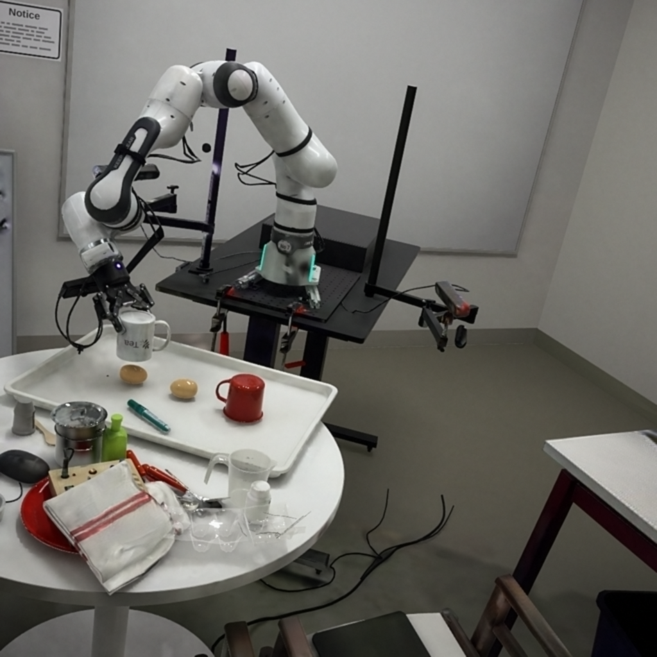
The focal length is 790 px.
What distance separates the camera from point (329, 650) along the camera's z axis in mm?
1605

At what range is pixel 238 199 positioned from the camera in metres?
3.566

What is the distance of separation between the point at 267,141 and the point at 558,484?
112.8 cm

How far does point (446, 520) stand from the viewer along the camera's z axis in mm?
2842

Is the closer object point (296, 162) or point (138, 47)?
point (296, 162)

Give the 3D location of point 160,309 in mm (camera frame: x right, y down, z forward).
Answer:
(-774, -87, 3641)

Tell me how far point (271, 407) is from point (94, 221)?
59.1cm

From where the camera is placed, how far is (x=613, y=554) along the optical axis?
9.356ft

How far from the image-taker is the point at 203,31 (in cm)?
320.5

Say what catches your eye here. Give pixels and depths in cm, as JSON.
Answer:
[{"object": "pot lid", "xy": [67, 414], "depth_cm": 150.3}, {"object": "metal container", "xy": [77, 433], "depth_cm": 147.2}, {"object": "white towel", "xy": [119, 536], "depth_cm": 126.0}, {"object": "chair", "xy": [448, 642], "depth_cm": 170.3}, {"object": "white printed mug", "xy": [129, 347], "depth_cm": 177.7}, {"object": "clear plastic packaging", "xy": [207, 521], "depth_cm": 139.8}]

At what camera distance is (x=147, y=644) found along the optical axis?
207.0 cm

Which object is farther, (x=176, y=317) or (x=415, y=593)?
(x=176, y=317)

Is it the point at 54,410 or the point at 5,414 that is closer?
the point at 54,410

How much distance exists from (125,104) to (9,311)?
97.4 cm

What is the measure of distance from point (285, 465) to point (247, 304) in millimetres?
666

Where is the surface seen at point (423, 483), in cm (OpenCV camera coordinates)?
(36.8, 60.2, 306.9)

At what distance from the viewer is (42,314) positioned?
3.417 metres

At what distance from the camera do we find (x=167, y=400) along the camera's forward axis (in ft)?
5.939
